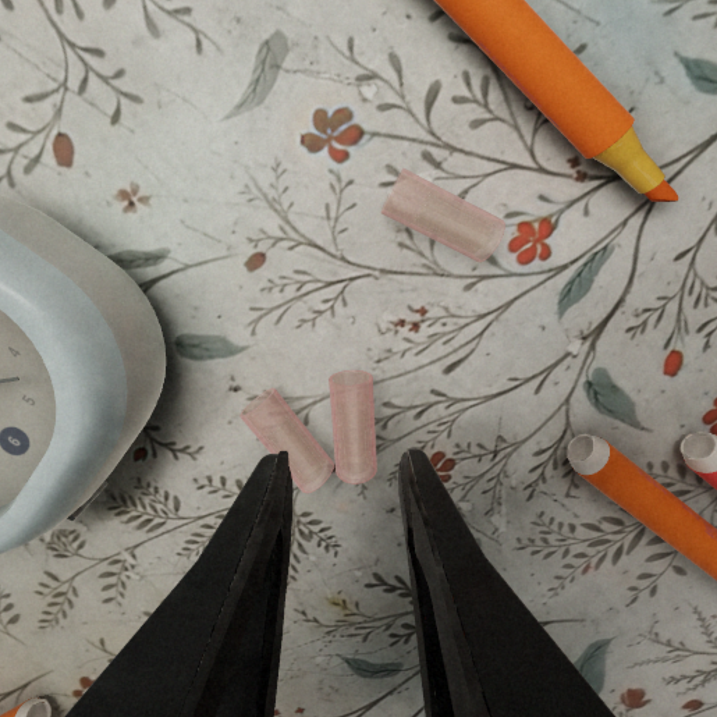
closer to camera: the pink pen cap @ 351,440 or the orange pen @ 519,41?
orange pen
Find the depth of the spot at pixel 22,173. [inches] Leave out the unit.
4.9
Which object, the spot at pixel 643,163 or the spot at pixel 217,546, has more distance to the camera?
spot at pixel 643,163
